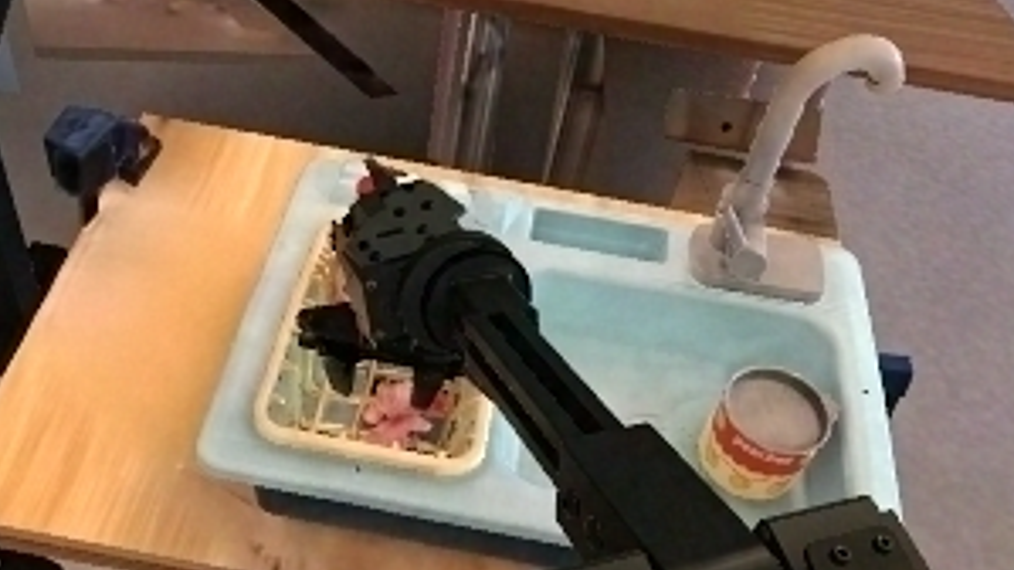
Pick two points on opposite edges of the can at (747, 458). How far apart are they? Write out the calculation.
True span ≈ 6.1 cm
Edges: (702, 434), (793, 484)
Apparent span = sqrt((793 - 702)^2 + (484 - 434)^2) = 104 px
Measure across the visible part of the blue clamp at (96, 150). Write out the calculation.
True span ≈ 7.9 cm
Edges: (54, 185), (135, 120)
Apparent span = sqrt((135 - 54)^2 + (185 - 120)^2) = 104 px
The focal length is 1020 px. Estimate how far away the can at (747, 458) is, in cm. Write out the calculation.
Distance from the camera = focal length * true span / apparent span = 1020 * 6.1 / 104 = 59.8 cm
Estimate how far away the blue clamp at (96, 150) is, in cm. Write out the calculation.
Distance from the camera = focal length * true span / apparent span = 1020 * 7.9 / 104 = 77.5 cm
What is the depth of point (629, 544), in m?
0.251
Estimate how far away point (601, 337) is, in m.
0.701
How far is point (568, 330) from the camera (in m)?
0.701
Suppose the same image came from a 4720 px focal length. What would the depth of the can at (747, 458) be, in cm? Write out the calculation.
Distance from the camera = focal length * true span / apparent span = 4720 * 6.1 / 104 = 276.8 cm
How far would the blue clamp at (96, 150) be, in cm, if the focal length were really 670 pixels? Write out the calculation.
Distance from the camera = focal length * true span / apparent span = 670 * 7.9 / 104 = 50.9 cm
